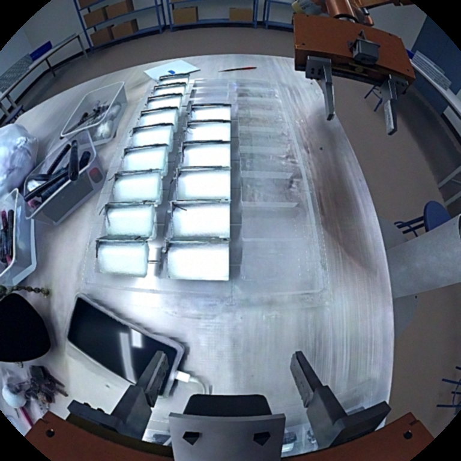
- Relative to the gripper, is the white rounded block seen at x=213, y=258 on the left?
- Yes
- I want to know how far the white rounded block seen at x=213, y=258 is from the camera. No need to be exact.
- 8 inches
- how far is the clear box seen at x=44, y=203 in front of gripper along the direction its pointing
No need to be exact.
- 4 inches
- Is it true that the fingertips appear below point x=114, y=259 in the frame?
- Yes
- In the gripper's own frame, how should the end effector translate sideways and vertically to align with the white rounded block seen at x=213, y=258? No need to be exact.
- 1 inch to the left and 2 inches up
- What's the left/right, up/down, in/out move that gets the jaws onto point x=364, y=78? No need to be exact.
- 7 inches to the right, 11 inches up and 3 inches forward
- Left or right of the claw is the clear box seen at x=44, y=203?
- Left
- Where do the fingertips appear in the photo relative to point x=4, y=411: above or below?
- Above
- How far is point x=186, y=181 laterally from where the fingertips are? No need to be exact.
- 2 inches to the left
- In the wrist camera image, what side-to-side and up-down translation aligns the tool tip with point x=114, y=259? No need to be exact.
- 5 inches to the left and 2 inches up
